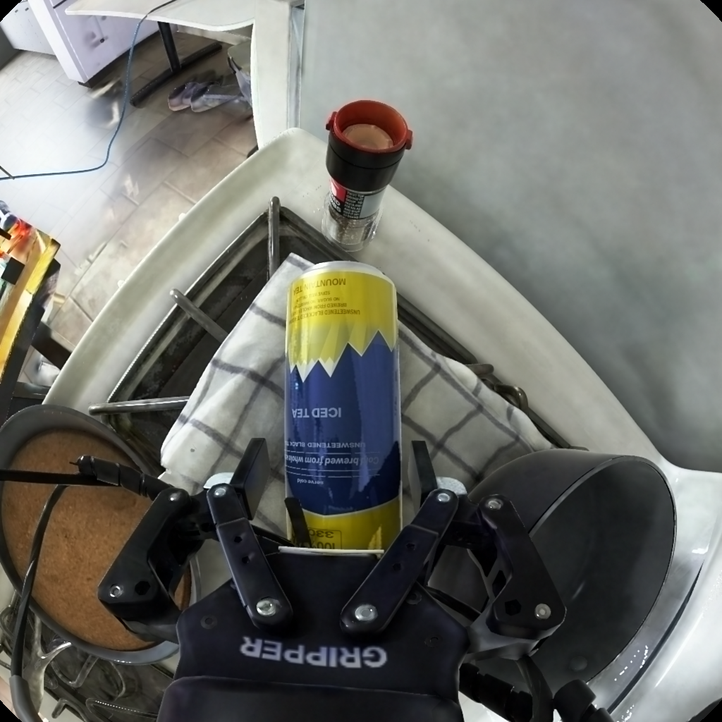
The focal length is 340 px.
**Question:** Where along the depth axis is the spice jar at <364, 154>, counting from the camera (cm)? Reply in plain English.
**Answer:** Looks like 14 centimeters.

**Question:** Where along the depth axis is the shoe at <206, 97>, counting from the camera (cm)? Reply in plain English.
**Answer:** Looks like 116 centimeters.

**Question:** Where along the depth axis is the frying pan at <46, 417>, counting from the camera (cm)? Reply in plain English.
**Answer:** Looks like 17 centimeters.

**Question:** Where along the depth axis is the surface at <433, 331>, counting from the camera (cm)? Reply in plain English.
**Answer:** Looks like 26 centimeters.

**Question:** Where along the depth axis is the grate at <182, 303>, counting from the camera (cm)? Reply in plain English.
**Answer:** Looks like 19 centimeters.

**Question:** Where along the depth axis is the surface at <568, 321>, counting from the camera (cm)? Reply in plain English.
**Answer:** Looks like 29 centimeters.

